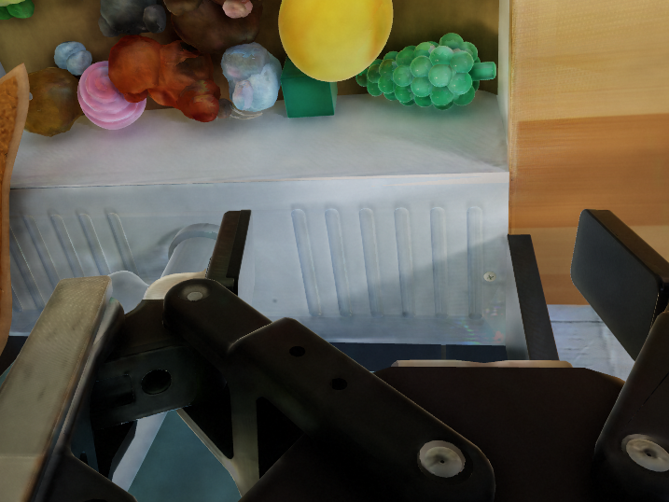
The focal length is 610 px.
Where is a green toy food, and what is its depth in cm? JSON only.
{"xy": [398, 75], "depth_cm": 35.5}
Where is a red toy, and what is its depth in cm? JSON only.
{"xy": [189, 78], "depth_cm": 37.0}
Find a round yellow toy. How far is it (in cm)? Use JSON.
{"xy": [334, 12], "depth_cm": 31.1}
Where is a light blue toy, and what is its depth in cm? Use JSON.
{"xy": [73, 56], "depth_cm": 39.2}
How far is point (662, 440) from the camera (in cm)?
7.5
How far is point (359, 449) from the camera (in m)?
0.075
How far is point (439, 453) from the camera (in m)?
0.073
